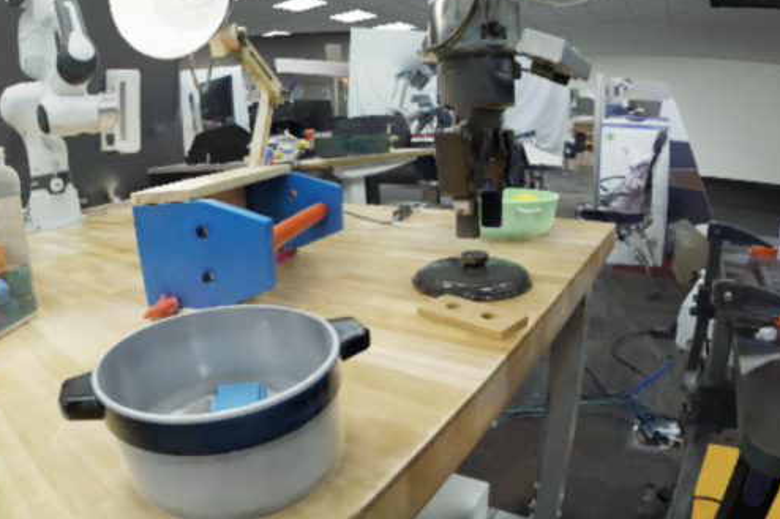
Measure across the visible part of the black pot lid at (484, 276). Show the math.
Physical span ≈ 12.1 cm
Edge pixels: (412, 276), (532, 276)
Apparent span = 532 - 412 = 120 px
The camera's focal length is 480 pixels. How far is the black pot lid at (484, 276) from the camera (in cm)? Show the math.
Distance = focal length × physical span / apparent span = 480 × 12.1 / 120 = 48.4 cm
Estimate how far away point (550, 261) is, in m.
0.566
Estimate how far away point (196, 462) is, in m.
0.166
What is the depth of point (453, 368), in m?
0.321
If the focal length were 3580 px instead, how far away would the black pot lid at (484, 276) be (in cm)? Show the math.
Distance = focal length × physical span / apparent span = 3580 × 12.1 / 120 = 361.0 cm
